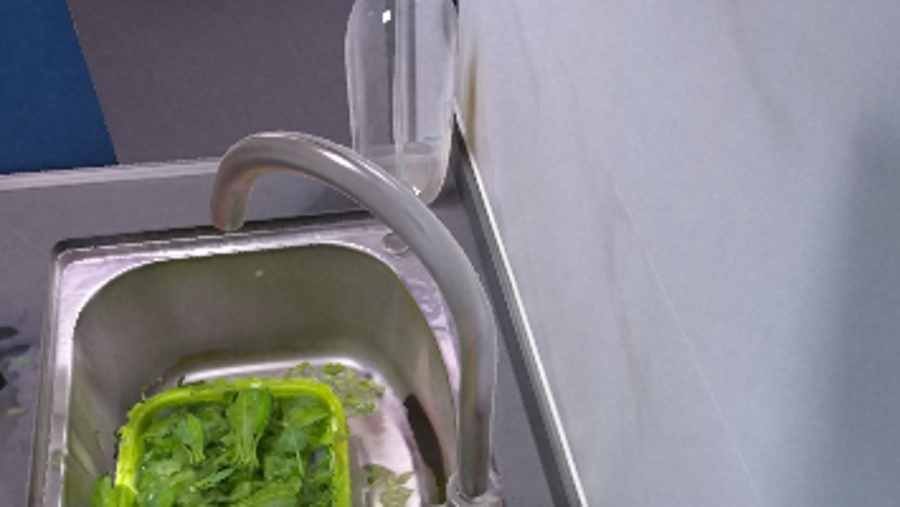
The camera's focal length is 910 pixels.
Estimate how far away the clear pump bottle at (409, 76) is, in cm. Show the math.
Actual span ≈ 10.6 cm
Opposite edges: (347, 72), (456, 80)
Span in pixels = √((456 − 347)² + (80 − 72)²) = 109 px
Distance = focal length × actual span ÷ span in pixels = 910 × 10.6 ÷ 109 = 88.5 cm
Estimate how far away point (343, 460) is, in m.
0.927
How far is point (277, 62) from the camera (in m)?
1.771
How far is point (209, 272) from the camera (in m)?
0.990
